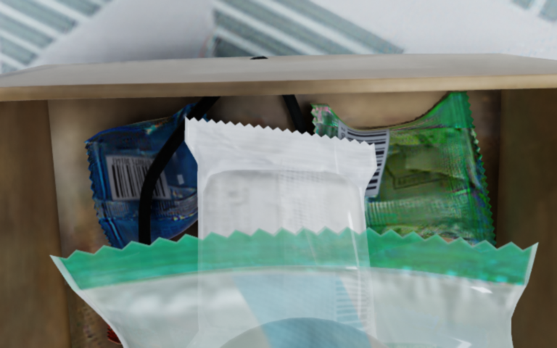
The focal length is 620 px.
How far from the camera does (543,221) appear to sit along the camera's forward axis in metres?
0.17

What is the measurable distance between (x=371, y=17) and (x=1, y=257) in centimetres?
13.4

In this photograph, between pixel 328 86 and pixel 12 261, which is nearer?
pixel 328 86

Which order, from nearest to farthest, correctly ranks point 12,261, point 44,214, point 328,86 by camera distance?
point 328,86, point 12,261, point 44,214

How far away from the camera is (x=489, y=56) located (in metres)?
0.18

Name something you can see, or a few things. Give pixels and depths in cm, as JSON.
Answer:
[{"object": "black cord", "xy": [170, 148], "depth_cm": 18.2}]

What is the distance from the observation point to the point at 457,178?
7.71 inches

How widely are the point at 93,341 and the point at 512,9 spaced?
18.3cm

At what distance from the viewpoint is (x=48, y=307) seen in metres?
0.19

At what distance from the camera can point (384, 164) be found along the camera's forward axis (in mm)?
187

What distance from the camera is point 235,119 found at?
20.3cm

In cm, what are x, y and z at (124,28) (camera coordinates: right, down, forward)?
(-5.1, -4.8, 20.6)

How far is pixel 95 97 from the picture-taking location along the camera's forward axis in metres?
0.12

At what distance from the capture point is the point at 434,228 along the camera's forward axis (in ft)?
0.63

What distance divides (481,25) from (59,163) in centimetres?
14.7

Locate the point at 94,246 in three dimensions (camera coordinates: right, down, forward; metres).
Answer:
(-0.062, 0.024, 0.210)

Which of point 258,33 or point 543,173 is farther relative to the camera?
point 258,33

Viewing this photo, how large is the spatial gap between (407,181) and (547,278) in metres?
0.05
